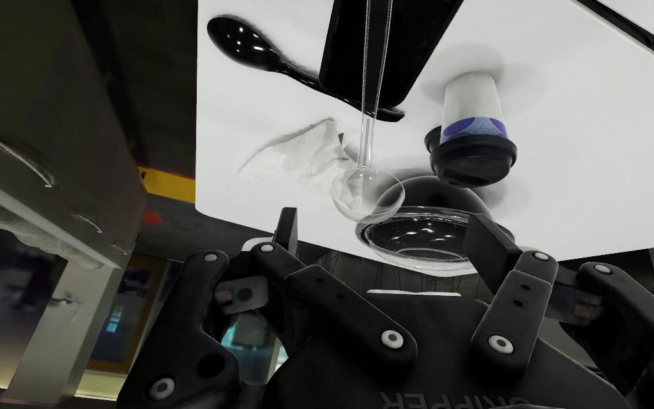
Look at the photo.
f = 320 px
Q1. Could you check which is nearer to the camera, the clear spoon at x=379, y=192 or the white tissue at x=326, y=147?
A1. the clear spoon

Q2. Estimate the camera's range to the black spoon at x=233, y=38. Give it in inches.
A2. 12.8 inches

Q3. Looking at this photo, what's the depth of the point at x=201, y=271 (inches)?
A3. 4.0 inches

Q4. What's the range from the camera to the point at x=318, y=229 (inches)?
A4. 36.1 inches

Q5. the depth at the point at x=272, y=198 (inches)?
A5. 29.6 inches

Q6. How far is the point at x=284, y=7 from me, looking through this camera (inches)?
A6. 11.9 inches

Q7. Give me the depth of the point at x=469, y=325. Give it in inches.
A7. 3.5 inches

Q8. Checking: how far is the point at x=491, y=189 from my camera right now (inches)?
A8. 21.7 inches

